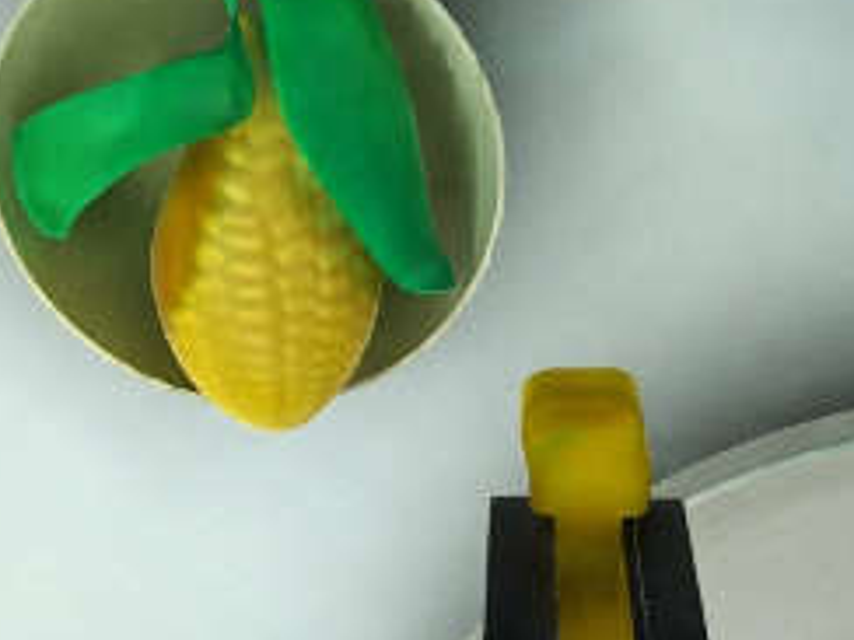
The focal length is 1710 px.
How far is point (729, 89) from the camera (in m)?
0.300
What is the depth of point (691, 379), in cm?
32.8
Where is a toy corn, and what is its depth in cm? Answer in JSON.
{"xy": [288, 204], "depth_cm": 25.5}
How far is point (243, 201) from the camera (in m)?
0.253
